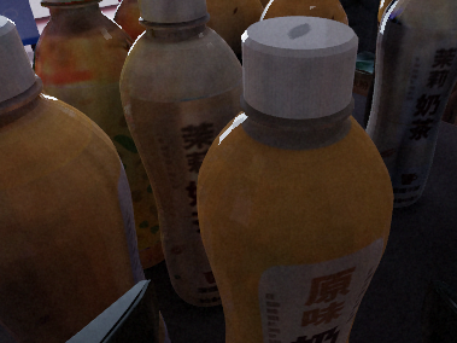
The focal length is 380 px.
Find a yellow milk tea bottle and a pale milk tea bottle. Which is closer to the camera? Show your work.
Yellow milk tea bottle: pixel (320, 176), depth ≈ 10.1 cm
Pale milk tea bottle: pixel (423, 48), depth ≈ 26.0 cm
Comparison: 10.1 < 26.0
Closer to the camera: yellow milk tea bottle
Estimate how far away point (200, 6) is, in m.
0.171
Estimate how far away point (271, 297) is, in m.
0.113
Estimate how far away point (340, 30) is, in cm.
9.9
